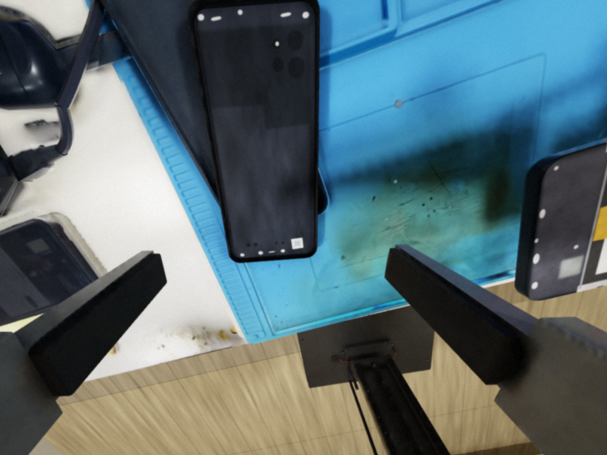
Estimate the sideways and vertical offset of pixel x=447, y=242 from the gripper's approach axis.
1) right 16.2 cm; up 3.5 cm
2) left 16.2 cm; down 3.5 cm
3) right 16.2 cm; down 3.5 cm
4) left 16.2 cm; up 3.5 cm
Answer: 3)
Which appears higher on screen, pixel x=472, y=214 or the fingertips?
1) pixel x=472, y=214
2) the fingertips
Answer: 1)
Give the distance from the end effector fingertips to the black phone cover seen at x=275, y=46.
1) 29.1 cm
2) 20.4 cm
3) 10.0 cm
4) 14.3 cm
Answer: 4)
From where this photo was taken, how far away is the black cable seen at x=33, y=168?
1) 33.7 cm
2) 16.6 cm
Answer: 2)
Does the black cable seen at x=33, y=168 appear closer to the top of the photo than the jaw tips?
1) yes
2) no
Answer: 1)
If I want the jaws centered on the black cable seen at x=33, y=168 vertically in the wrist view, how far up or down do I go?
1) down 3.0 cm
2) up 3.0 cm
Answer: 2)
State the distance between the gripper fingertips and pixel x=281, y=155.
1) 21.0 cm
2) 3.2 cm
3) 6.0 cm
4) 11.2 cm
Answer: 4)
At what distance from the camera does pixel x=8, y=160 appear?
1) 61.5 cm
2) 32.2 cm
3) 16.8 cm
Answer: 3)
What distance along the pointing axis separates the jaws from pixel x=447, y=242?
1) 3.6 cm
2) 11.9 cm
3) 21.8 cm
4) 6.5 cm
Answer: 2)
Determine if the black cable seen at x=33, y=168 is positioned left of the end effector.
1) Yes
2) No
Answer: 1)
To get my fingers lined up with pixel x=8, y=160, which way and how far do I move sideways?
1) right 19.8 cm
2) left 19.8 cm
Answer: 2)
